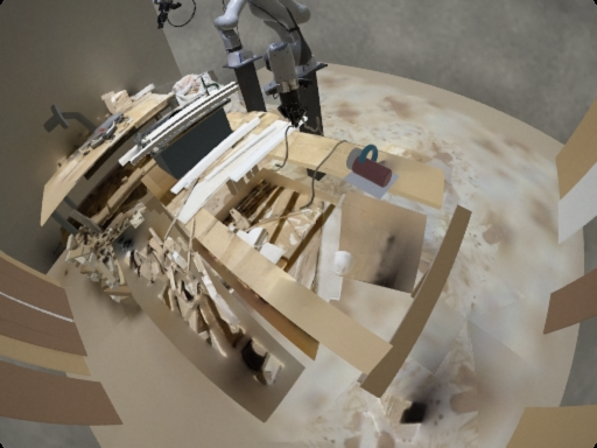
The long white strip at (177,125) sits 106.7 centimeters from the camera.
Along the camera's viewing axis, the dark red cylinder at (371,175) is 93.6 centimeters out.
Pixel (84,244) appears at a camera distance of 150.9 centimeters.
In camera coordinates, pixel (195,183) has a depth of 114.4 centimeters.
The estimated depth of pixel (86,154) from the camera is 152.6 centimeters.
The Euclidean distance from the dark red cylinder at (371,175) to the long white strip at (177,125) measures 91.3 centimeters.
Of pixel (233,47) and pixel (161,14), nearest the camera position is pixel (161,14).
